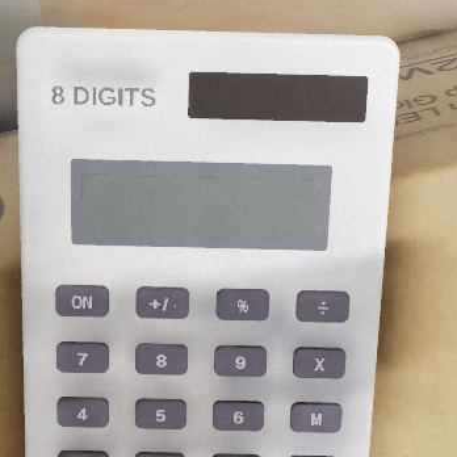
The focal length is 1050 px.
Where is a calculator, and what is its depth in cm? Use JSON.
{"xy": [255, 259], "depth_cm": 15.7}
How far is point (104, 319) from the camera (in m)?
0.160
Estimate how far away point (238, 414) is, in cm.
16.3
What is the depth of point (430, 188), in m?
0.161
